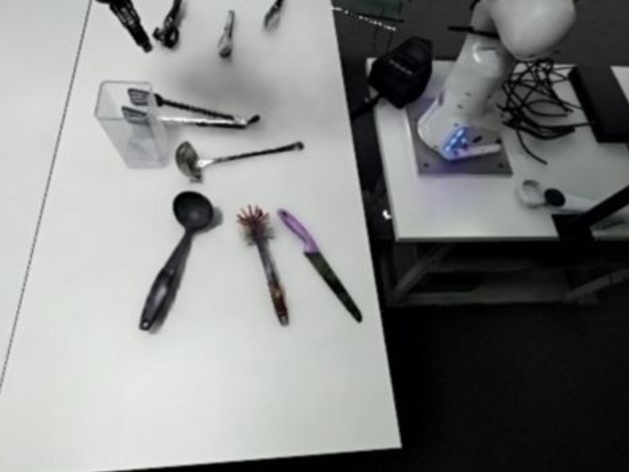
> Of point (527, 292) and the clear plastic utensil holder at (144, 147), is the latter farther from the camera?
Nope
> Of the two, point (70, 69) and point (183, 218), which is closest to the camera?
point (183, 218)
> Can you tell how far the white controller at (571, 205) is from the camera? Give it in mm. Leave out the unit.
954
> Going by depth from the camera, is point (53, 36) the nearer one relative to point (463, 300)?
Yep
